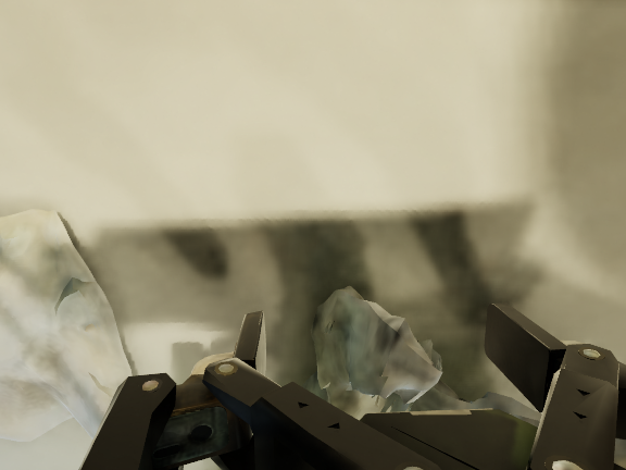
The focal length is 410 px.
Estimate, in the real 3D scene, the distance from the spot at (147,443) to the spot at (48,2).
Roughly 126 millimetres.
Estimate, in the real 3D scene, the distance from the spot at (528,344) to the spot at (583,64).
Roughly 86 millimetres.
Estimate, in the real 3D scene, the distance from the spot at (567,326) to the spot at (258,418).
Roughly 139 millimetres.
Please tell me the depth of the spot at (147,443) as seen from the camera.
82 millimetres or so.
